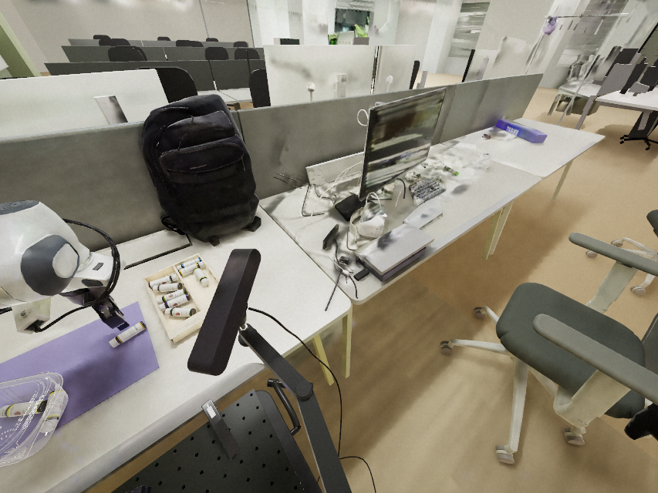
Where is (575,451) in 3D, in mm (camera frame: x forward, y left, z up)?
(1041, -1112, -920)

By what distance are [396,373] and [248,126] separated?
1.412 metres

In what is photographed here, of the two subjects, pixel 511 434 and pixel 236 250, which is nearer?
pixel 236 250

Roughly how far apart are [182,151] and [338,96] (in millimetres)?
1195

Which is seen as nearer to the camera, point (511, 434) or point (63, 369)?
point (63, 369)

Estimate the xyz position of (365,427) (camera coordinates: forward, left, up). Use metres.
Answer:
(1.103, -0.172, -0.843)

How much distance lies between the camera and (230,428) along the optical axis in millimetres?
471

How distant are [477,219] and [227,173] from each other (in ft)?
3.683

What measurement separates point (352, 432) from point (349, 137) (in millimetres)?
1500

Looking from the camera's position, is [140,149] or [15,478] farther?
[140,149]

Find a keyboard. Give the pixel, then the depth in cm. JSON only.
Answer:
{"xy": [423, 192], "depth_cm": 126.0}

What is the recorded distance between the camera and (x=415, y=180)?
4.620 feet

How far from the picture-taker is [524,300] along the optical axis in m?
1.107

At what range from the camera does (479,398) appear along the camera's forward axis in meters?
1.192

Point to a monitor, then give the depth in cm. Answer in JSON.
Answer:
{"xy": [407, 145], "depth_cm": 113.4}

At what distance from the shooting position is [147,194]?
0.923 metres

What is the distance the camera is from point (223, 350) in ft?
0.982

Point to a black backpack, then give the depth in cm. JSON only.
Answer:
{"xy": [210, 159], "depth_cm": 81.7}

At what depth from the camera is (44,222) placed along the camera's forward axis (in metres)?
0.420

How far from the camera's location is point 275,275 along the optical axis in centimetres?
84.2
